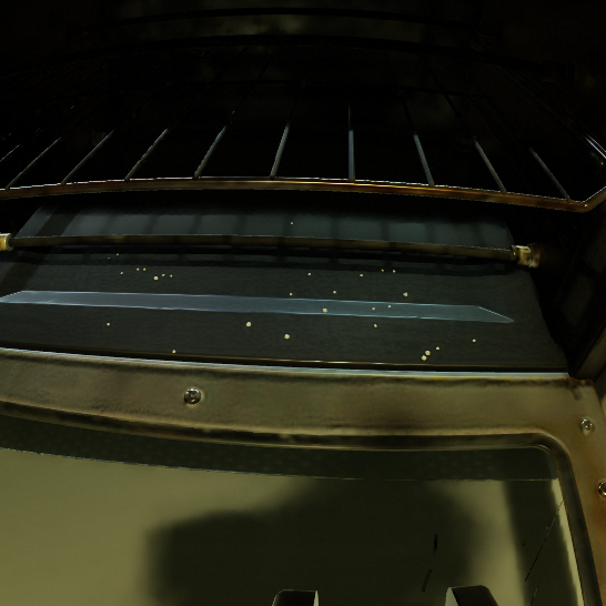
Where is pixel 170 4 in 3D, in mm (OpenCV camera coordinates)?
(-119, -251, 319)

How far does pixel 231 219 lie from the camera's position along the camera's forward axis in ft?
0.900

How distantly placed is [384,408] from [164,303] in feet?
0.380

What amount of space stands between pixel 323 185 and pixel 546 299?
136mm

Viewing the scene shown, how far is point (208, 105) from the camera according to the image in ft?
1.234

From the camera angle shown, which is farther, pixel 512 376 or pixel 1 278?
pixel 1 278

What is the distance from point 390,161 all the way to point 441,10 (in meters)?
0.137

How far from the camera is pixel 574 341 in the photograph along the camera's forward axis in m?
0.175

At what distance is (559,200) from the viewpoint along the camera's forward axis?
0.463ft

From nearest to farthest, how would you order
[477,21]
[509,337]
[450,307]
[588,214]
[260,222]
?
[588,214], [509,337], [450,307], [260,222], [477,21]

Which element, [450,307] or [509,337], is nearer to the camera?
[509,337]

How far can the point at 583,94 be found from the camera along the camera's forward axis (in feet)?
0.535

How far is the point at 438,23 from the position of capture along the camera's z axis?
0.264 m

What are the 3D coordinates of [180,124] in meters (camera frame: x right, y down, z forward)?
(-0.114, -0.161, 0.383)

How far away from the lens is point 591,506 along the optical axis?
0.133 meters

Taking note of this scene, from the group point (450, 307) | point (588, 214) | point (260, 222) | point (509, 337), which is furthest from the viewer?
point (260, 222)

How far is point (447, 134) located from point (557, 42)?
0.190 m

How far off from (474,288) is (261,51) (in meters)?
0.271

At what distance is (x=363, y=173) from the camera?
0.319 m

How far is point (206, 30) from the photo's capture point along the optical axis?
1.100 feet

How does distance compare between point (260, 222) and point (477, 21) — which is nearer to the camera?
point (260, 222)

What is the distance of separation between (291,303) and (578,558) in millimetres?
166

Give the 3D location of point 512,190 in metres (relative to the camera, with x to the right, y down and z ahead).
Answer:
(0.128, -0.071, 0.255)
